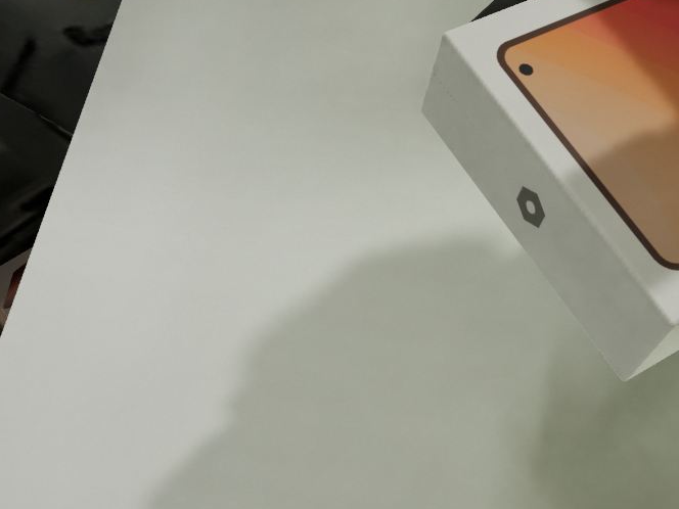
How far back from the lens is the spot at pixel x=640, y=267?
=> About 206 millimeters.
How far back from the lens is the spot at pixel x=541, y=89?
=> About 226 millimeters.
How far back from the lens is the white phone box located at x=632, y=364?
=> About 217 millimeters.
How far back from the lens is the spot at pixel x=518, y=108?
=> About 222 millimeters.
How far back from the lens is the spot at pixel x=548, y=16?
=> About 237 millimeters.
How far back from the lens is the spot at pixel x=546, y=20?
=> About 236 millimeters.
